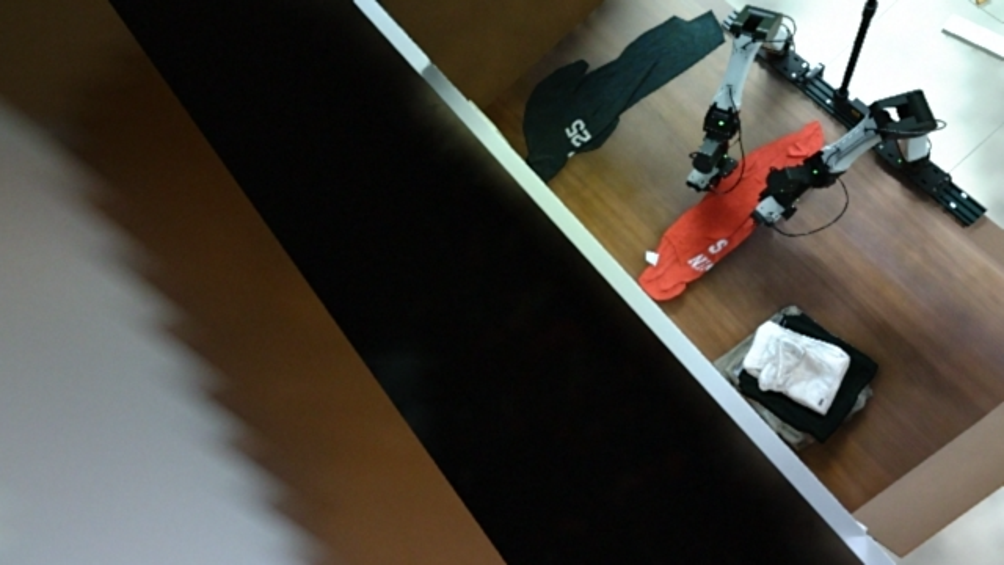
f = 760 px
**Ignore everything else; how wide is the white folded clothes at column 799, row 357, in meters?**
0.16 metres

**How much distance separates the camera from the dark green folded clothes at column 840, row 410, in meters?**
1.94 metres

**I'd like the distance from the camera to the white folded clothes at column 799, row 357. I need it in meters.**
1.97 metres

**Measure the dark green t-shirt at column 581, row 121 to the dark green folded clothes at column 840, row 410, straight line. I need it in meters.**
1.12 metres

